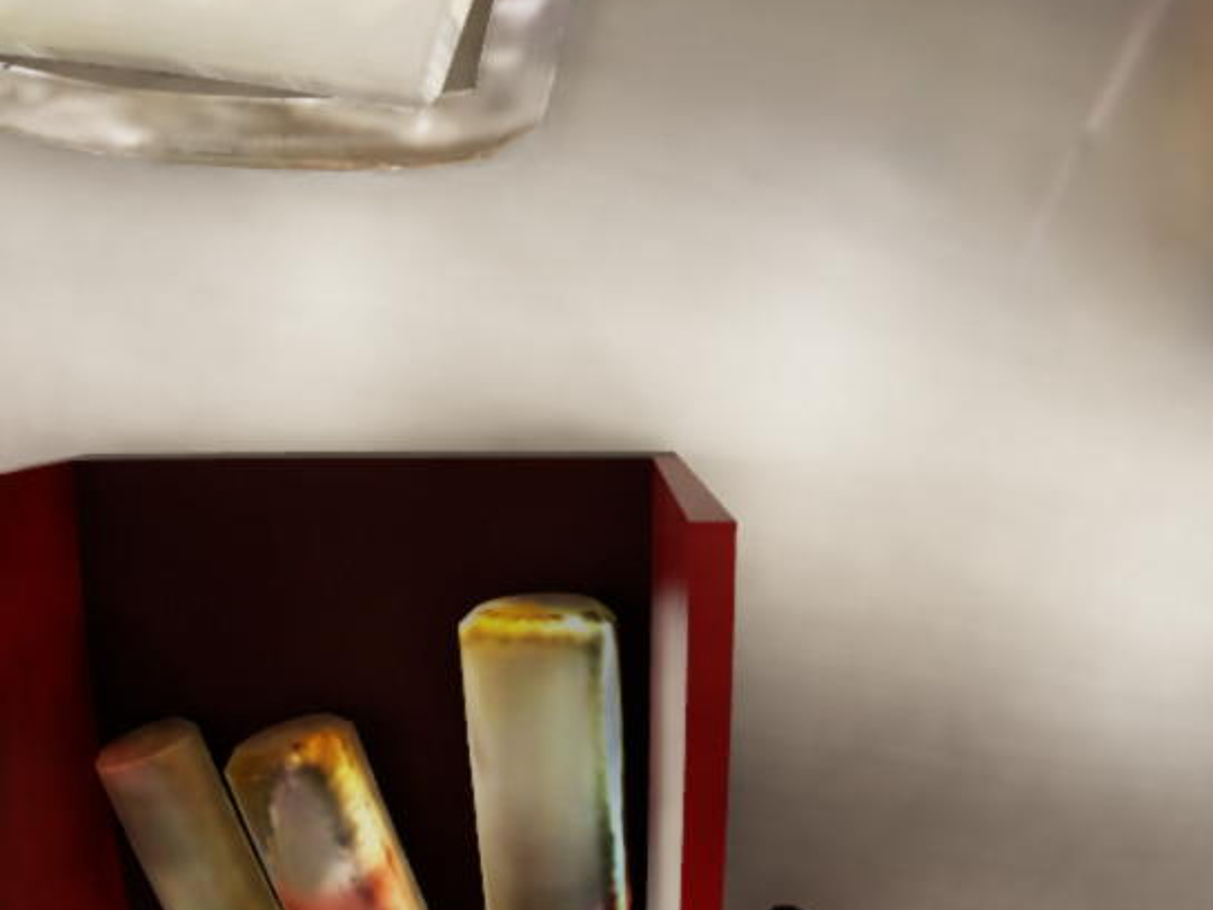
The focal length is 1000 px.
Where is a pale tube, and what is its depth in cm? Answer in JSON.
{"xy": [555, 766], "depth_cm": 12.8}
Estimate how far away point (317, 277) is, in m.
0.15
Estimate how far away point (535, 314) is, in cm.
15.4
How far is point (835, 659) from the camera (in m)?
0.16
